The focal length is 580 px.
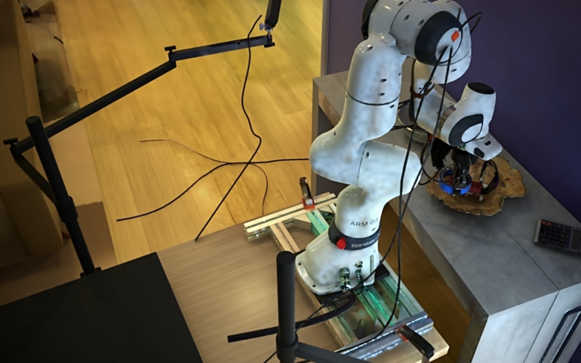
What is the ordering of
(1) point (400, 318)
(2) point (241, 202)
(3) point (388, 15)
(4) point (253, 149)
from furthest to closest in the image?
(4) point (253, 149)
(2) point (241, 202)
(1) point (400, 318)
(3) point (388, 15)

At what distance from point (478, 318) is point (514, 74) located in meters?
0.81

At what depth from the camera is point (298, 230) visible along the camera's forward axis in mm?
1694

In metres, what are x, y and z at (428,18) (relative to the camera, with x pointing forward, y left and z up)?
(1.086, -0.256, 0.303)

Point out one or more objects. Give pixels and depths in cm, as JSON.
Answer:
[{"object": "black sunglasses", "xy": [489, 187], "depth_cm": 180.8}, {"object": "calculator", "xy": [561, 237], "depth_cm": 168.2}]

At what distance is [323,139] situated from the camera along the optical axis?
1308 mm

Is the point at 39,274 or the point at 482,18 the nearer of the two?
the point at 482,18

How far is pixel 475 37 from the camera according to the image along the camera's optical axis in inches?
79.53

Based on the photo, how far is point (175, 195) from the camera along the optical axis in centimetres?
293.2

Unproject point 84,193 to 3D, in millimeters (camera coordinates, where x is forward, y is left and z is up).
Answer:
(2934, 1033, -60)

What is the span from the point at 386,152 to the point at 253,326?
0.55 meters

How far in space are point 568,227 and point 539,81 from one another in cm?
45.1

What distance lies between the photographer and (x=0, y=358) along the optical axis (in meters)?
1.29

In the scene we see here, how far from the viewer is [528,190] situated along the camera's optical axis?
1.85m

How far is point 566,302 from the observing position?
64.54 inches

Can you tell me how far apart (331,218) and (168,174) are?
1539mm

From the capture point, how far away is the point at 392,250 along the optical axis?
2658mm

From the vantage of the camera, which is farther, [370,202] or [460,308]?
[460,308]
